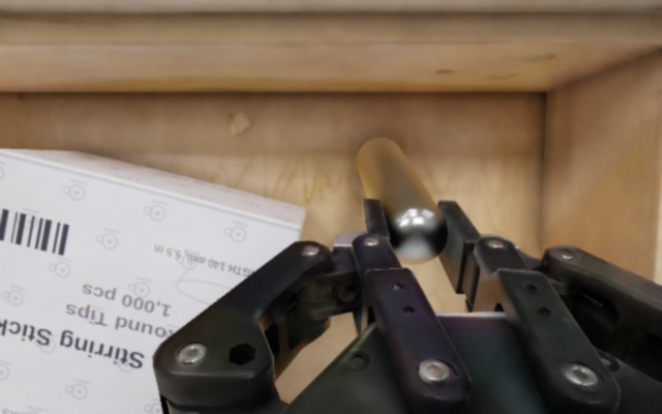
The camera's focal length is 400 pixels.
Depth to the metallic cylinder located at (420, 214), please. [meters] 0.15
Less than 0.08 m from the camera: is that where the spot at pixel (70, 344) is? no
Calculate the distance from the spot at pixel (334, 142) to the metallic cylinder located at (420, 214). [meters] 0.11
